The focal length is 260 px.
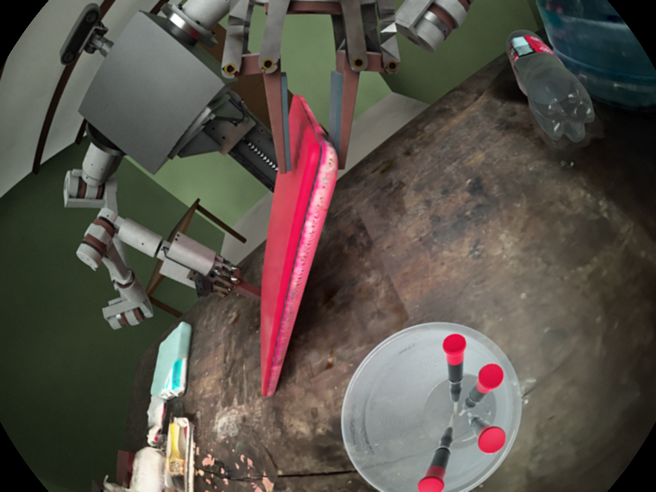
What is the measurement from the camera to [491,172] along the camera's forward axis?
298 mm

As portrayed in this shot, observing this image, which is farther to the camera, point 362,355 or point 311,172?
point 362,355

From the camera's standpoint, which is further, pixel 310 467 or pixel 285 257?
pixel 310 467

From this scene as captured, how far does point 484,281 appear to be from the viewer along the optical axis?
239mm

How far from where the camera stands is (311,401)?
29.2cm

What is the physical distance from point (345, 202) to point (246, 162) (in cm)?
43.9

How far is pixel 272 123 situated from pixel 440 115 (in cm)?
44.4

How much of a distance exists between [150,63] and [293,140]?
438 mm

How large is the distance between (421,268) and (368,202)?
18.4cm

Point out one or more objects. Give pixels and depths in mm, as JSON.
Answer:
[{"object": "red laptop", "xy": [303, 184], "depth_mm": 130}, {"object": "black red screwdriver", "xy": [437, 462], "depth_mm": 100}, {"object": "clear soda bottle", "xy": [553, 101], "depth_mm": 184}]

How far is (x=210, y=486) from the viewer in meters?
0.284

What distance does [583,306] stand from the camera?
149 mm

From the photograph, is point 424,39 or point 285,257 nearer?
point 285,257

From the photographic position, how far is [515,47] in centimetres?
23.5

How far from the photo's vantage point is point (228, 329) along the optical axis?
1.704ft

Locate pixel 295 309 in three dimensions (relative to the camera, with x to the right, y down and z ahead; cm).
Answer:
(-2.5, 5.0, 19.6)

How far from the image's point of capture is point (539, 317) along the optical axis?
178 millimetres

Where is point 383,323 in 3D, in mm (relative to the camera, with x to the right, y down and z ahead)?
(67, 94, 296)
